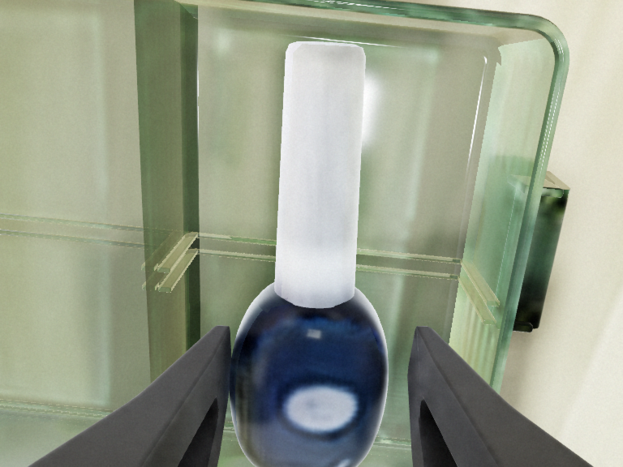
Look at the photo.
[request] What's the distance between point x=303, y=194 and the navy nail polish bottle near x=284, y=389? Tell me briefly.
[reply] Estimated: 4 cm.
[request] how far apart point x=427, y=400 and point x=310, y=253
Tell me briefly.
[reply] About 3 cm apart.
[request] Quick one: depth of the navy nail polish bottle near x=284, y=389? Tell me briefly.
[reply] About 11 cm.
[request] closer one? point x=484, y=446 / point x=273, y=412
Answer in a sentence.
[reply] Point x=484, y=446 is closest.
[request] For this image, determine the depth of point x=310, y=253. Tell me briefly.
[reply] 10 cm or so.
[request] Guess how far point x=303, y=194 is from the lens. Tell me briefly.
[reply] Depth: 10 cm.
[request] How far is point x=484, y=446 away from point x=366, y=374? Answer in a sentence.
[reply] The distance is about 4 cm.
